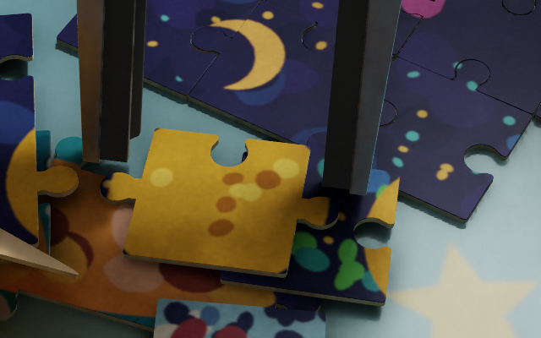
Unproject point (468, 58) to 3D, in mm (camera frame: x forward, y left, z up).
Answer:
(591, -58, 33)

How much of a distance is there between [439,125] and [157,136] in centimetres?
8.1

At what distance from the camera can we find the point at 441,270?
542 millimetres

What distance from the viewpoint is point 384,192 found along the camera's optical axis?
1.813ft

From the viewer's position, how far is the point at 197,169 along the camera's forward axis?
552mm

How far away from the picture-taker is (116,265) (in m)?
0.533

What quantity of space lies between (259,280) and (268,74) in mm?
77

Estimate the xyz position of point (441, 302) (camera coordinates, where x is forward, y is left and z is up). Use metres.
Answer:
(0.535, -0.046, -0.036)

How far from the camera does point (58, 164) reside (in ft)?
1.820

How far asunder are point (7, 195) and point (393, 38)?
4.47 inches

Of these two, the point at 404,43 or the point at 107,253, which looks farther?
the point at 404,43

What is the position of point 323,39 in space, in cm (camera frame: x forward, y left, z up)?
(59.2, -1.6, 3.8)

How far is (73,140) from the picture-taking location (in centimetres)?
56.1

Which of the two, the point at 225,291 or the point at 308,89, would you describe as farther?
the point at 308,89

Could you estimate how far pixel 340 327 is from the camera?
1.732 feet

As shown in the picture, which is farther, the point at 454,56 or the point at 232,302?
the point at 454,56

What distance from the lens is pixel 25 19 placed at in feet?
1.919

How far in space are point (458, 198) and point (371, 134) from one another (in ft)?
0.144

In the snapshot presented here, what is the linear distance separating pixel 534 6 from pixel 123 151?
146 mm

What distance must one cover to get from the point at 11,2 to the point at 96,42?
0.083m

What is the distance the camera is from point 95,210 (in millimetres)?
545
